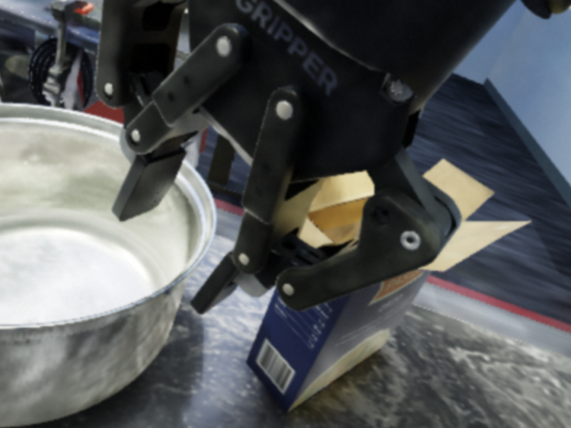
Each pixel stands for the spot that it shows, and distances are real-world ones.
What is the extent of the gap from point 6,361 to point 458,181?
0.274 m

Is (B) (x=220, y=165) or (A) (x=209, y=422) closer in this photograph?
(A) (x=209, y=422)

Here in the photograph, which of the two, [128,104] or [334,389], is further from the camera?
[334,389]

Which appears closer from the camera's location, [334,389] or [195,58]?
[195,58]

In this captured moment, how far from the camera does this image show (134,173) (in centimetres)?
18.1

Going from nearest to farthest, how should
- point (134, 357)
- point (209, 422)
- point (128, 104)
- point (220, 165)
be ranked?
point (128, 104), point (134, 357), point (209, 422), point (220, 165)

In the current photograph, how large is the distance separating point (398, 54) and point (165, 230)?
0.250 m

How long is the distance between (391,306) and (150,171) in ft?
0.579

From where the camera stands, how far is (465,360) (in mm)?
382

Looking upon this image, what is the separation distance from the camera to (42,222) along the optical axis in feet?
1.114

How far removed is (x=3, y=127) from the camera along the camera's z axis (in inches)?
11.51

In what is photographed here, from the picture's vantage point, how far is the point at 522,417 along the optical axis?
352 mm

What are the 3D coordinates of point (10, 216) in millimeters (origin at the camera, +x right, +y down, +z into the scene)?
(-186, 1, 329)

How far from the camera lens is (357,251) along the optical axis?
13.4 centimetres

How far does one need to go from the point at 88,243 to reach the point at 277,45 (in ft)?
0.868

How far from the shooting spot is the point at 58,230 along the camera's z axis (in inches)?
13.49

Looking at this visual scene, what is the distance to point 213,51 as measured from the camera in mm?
134

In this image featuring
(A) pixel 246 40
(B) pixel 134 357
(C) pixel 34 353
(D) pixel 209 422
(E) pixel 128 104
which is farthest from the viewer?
(D) pixel 209 422

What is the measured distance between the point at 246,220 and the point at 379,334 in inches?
7.91

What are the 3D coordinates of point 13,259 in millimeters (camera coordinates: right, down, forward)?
(-175, 30, 313)

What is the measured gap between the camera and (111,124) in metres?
0.312

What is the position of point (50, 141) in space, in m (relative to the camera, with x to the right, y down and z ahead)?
(-0.151, -0.047, 0.310)

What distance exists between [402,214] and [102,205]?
0.891 ft
